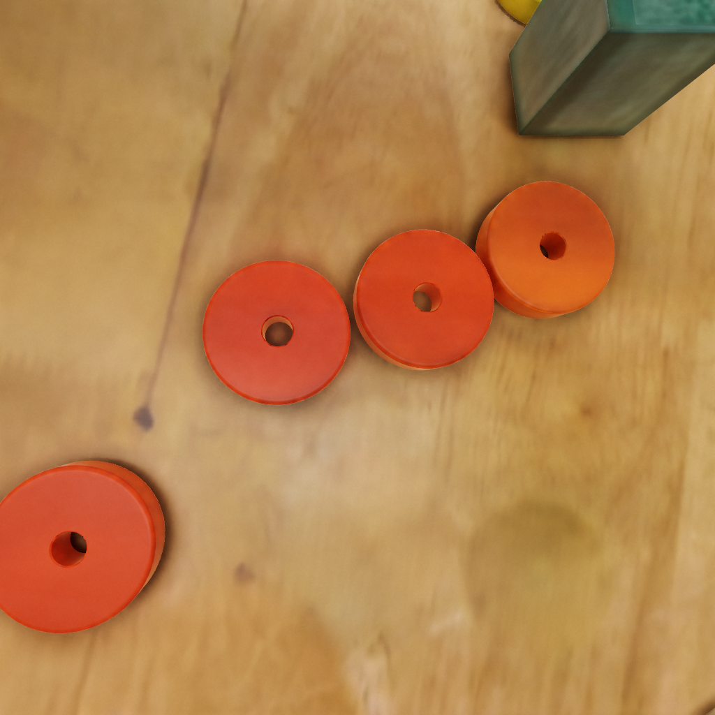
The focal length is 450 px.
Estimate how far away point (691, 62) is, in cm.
10.7
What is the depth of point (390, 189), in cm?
12.9
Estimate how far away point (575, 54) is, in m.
0.106
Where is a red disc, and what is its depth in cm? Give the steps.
Pixel: (40, 596)
Opposite edges: (82, 460), (82, 630)
Size in pixels = 630 - 460 = 170 px
Real size ~ 3.7 cm
Depth = focal length * real size / size in pixels = 450 * 3.7 / 170 = 9.8 cm
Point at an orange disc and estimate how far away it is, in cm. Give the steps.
Pixel: (524, 230)
Opposite edges: (520, 187), (572, 312)
Size in pixels = sqrt((572 - 520)**2 + (312 - 187)**2) = 135 px
Real size ~ 3.7 cm
Depth = focal length * real size / size in pixels = 450 * 3.7 / 135 = 12.3 cm
